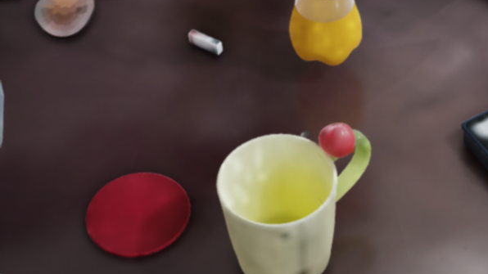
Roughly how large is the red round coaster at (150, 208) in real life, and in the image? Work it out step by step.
Real size ≈ 8.9 cm
Opposite edges: (91, 238), (184, 191)
Size in the image = sqrt((184 - 91)^2 + (238 - 191)^2) = 104 px
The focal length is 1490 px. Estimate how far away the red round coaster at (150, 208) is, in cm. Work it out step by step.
Depth = focal length * real size / size in the image = 1490 * 8.9 / 104 = 127.5 cm
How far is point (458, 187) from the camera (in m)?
1.26
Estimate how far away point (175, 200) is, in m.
1.26
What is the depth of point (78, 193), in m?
1.28
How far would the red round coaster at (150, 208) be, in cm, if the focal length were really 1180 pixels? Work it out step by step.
Depth = focal length * real size / size in the image = 1180 * 8.9 / 104 = 101.0 cm
